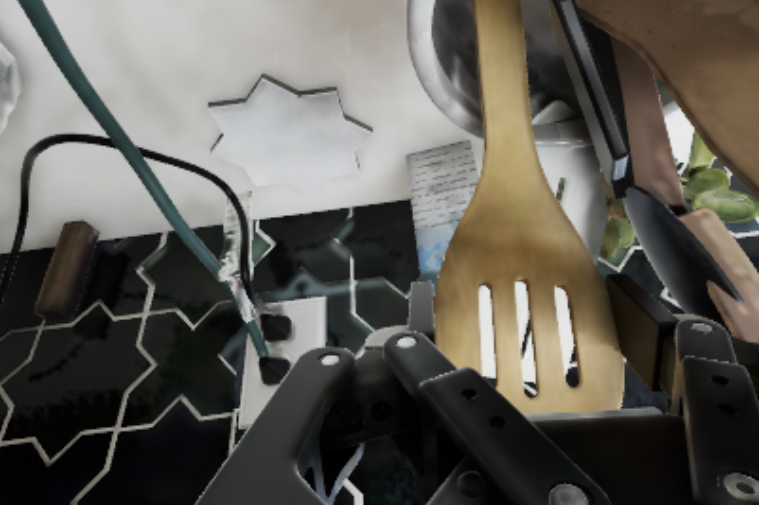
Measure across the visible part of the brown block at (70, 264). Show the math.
Actual size ≈ 10.5 cm
Opposite edges: (51, 321), (85, 221)
Apparent size = √((85 - 51)² + (321 - 221)²) = 106 px
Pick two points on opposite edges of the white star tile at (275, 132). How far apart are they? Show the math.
Actual size ≈ 12.3 cm
Opposite edges: (216, 121), (357, 148)
Apparent size = √((357 - 216)² + (148 - 121)²) = 144 px
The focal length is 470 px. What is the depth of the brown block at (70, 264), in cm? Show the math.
Depth = focal length · actual size / apparent size = 470 · 10.5 / 106 = 46.6 cm
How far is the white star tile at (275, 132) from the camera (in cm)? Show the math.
Depth = focal length · actual size / apparent size = 470 · 12.3 / 144 = 40.1 cm
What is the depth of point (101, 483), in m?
0.39
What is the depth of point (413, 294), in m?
0.15
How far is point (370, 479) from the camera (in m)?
0.38
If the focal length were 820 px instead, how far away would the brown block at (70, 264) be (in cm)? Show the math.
Depth = focal length · actual size / apparent size = 820 · 10.5 / 106 = 81.2 cm
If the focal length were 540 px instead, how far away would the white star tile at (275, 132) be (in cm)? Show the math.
Depth = focal length · actual size / apparent size = 540 · 12.3 / 144 = 46.1 cm
